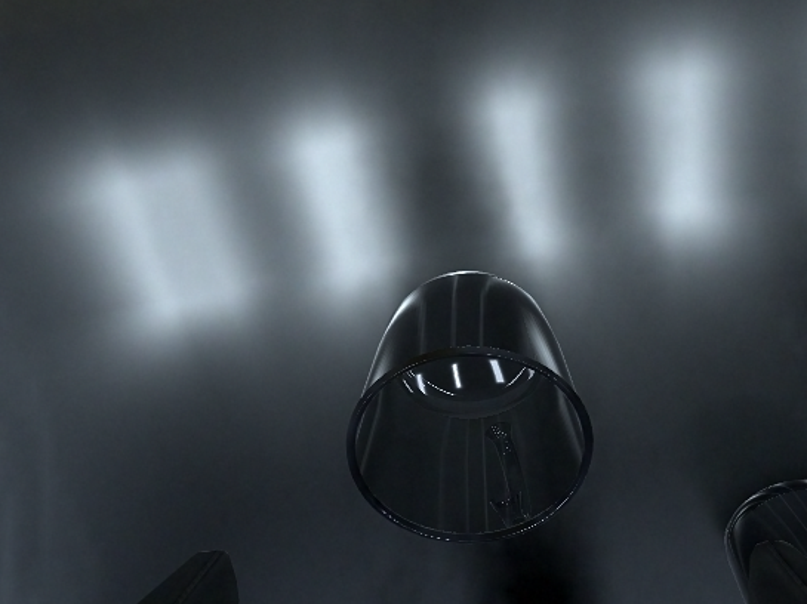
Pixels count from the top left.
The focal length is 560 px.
Is the gripper lined up with the point at column 394, row 515 to within 2 inches?

Yep

Is the gripper lined up with the point at column 59, row 358 to within 2 inches?

Nope

Along the tool's pointing axis, how far past the tip is the point at column 59, row 358? Tell me briefly.

About 3.0 inches, forward only.

Teleop check — nudging the hand 3 inches forward, would it still be short of the point at column 394, row 515?

Nope

